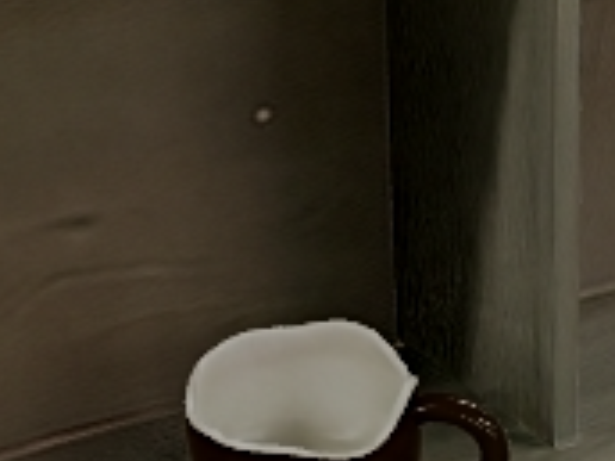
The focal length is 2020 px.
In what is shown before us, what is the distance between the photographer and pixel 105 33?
0.911 meters

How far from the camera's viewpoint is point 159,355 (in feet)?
3.224

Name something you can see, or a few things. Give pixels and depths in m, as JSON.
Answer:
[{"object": "dark brown mug", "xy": [345, 398], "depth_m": 0.917}]

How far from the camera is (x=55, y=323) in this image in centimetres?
95.0

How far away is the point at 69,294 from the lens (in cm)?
94.8

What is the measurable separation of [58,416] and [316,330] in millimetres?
148

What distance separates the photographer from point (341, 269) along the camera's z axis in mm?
1014

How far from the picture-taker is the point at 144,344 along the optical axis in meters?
0.977

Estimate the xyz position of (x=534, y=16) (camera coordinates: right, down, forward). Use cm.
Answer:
(9.5, -9.0, 86.2)

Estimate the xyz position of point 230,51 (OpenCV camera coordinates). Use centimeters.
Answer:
(-3.6, -8.3, 94.4)

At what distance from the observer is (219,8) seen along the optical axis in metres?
0.934

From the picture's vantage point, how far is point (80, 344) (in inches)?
37.81
